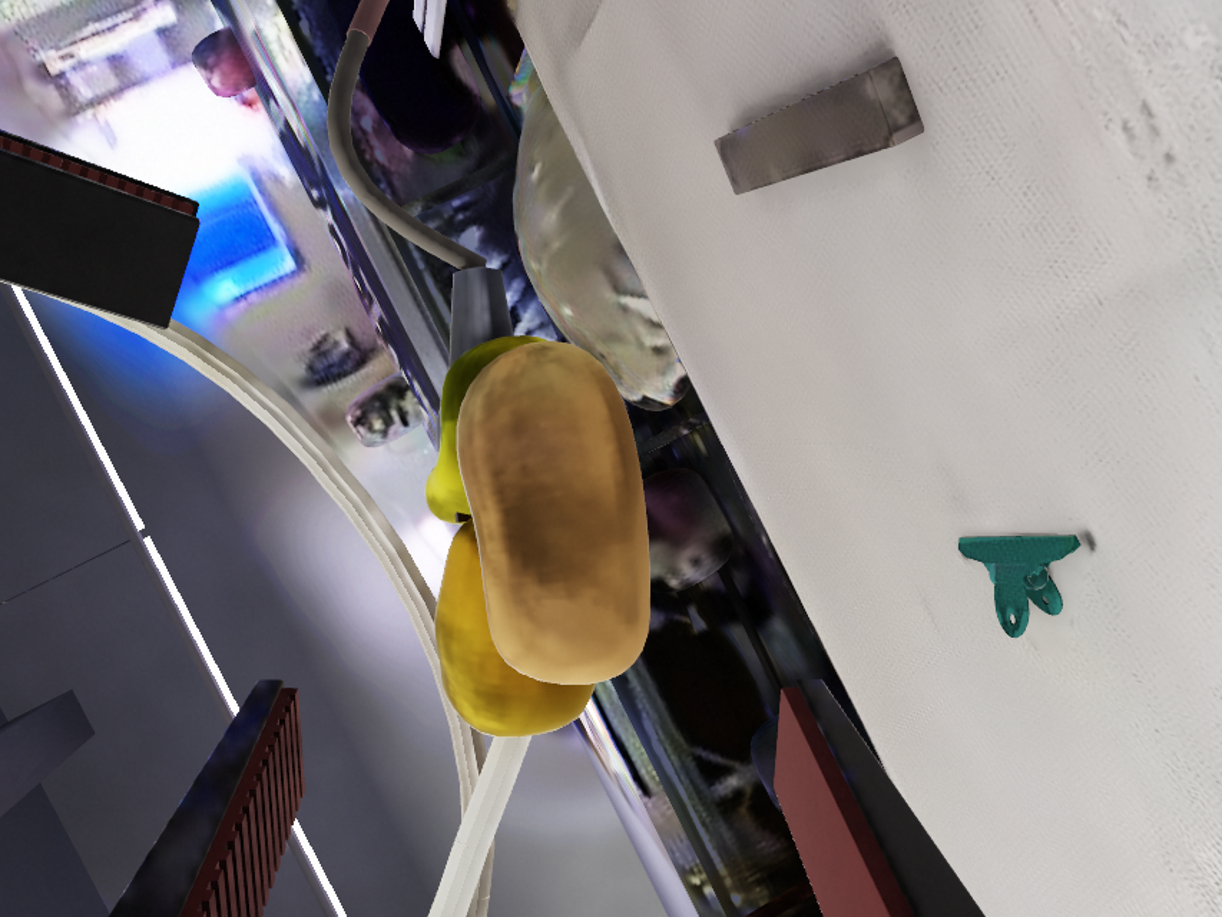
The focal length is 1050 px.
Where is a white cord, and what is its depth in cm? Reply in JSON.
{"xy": [503, 777], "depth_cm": 26.6}
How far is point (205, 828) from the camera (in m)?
0.148
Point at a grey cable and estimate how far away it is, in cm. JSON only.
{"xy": [462, 257], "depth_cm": 26.8}
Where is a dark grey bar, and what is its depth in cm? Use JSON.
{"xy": [843, 109], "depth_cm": 65.1}
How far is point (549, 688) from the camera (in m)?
0.253
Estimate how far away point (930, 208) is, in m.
0.652
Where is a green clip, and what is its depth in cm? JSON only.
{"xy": [1027, 553], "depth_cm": 71.6}
